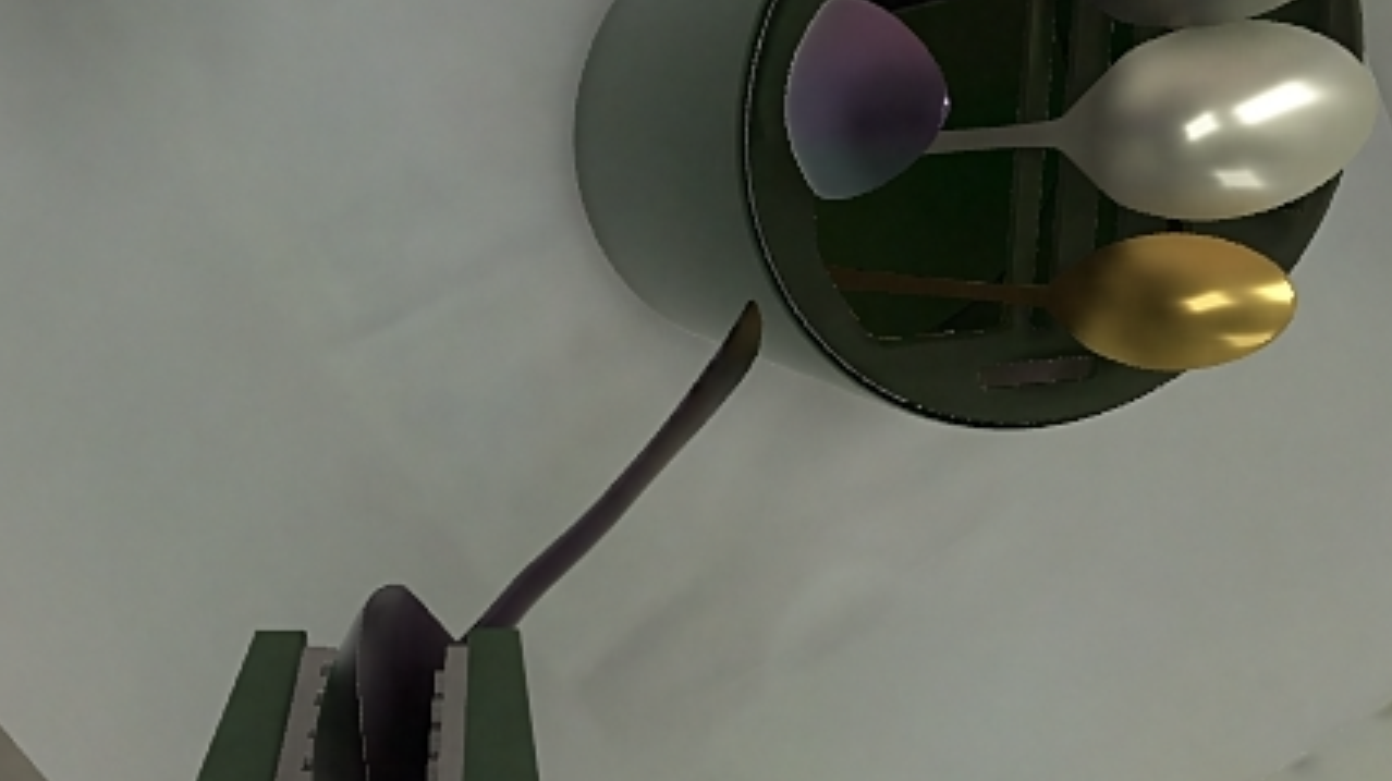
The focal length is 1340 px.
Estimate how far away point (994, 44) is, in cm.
42.7
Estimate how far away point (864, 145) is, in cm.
25.4
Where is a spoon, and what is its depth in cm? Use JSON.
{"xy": [844, 93], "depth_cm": 25.5}
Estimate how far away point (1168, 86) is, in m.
0.268
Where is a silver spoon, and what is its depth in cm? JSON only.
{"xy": [1269, 112], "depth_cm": 26.0}
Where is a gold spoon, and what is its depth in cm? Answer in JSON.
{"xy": [1151, 282], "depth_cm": 27.5}
